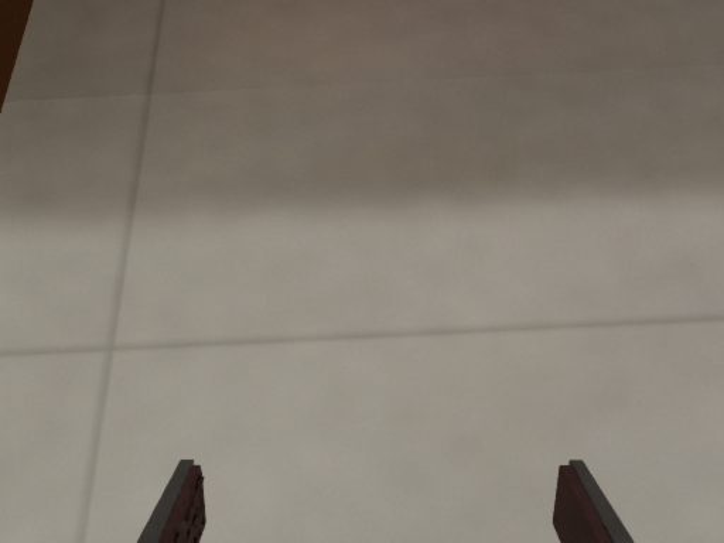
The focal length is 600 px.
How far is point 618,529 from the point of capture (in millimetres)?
135

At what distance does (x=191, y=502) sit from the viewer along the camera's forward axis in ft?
0.49

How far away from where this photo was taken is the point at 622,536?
0.13 meters

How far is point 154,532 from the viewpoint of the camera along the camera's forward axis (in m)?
0.13

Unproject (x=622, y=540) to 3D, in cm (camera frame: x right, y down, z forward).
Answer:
(5.8, 5.9, 13.2)

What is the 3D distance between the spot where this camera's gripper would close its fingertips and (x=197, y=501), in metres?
0.05

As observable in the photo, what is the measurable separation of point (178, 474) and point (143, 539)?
0.02m

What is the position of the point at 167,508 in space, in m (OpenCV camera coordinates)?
(-0.046, 0.056, 0.142)

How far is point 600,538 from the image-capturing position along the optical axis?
134mm

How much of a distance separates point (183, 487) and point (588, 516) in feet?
0.32

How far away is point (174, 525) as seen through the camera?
0.14 metres

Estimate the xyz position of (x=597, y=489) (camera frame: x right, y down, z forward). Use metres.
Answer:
(0.058, 0.054, 0.148)

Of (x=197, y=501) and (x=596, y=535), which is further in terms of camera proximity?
(x=197, y=501)

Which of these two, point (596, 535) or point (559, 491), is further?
point (559, 491)

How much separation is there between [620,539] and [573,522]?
1.7 cm

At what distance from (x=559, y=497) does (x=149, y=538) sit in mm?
103

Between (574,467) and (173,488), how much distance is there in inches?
4.05

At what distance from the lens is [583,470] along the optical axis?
155 mm

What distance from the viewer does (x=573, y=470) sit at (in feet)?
0.51

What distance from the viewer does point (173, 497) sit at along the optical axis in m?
0.14

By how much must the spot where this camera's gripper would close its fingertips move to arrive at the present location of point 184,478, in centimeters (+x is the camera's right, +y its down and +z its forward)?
(-5.0, -0.7, -1.0)

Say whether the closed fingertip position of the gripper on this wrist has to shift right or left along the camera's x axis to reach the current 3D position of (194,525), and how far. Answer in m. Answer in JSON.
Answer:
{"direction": "left", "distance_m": 0.047}
